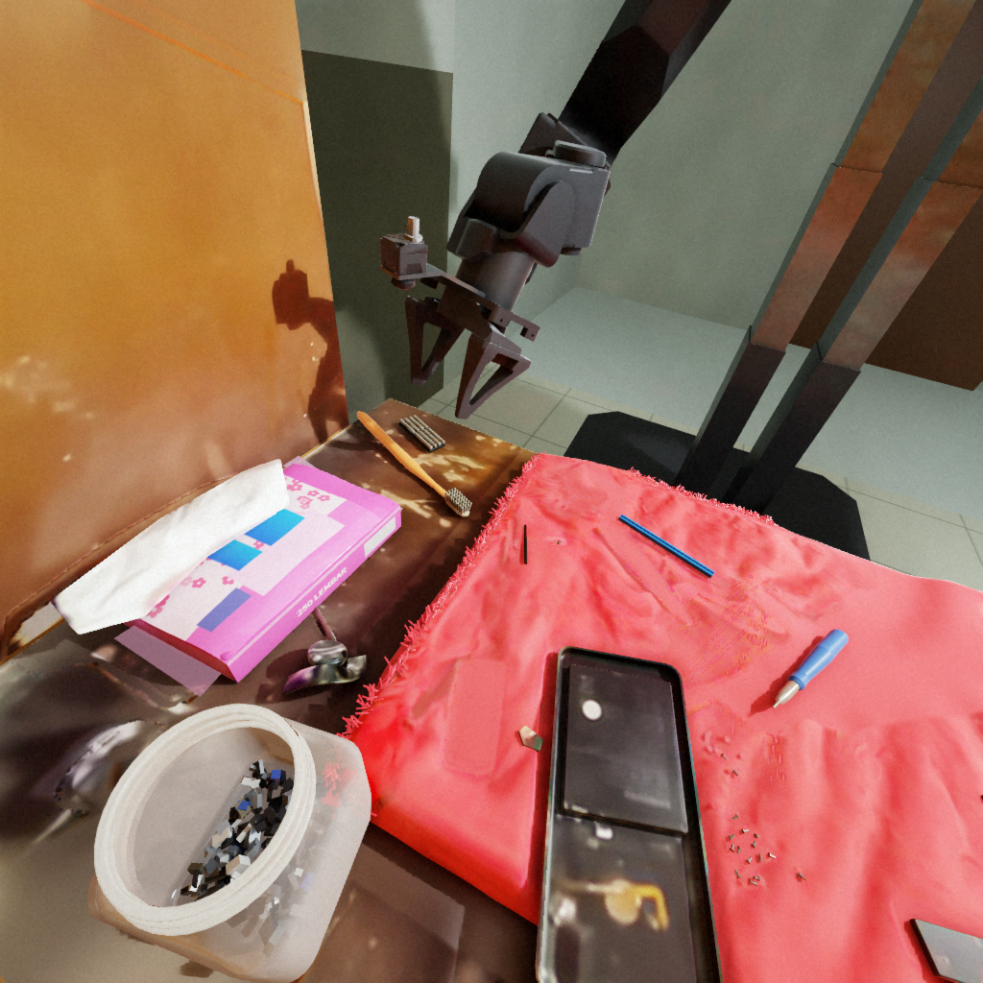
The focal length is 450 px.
Measured across, the pink tissue pack comes to five inches.
When the black phone housing and the pink tissue pack are compared by distance to the camera, the closer is the black phone housing.
